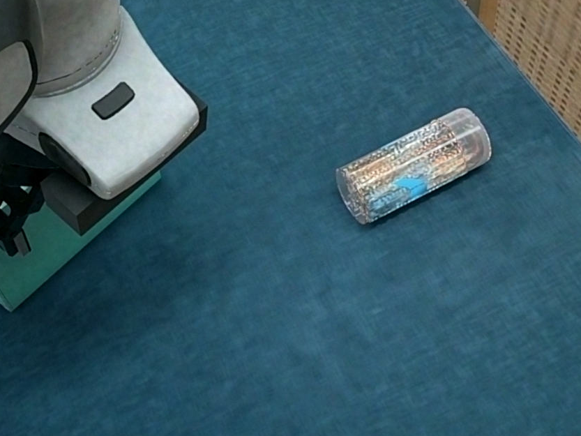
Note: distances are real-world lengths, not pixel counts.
range the point at (115, 31) to the point at (30, 185) ... 14.3 cm.
the clear jar at pixel (421, 172) depth from viewpoint ... 64.3 cm.
farther from camera (the point at (47, 23) vs the point at (164, 87)) ... The point at (164, 87).
line length the clear jar at pixel (421, 172) to the point at (77, 1) ... 35.0 cm.
Distance (the point at (572, 47), the point at (47, 23)) ... 108.5 cm.
greater camera distance (the point at (77, 1), the point at (80, 221)) ... The point at (80, 221).
shallower of the point at (30, 185) and the point at (115, 31) ... The point at (115, 31).
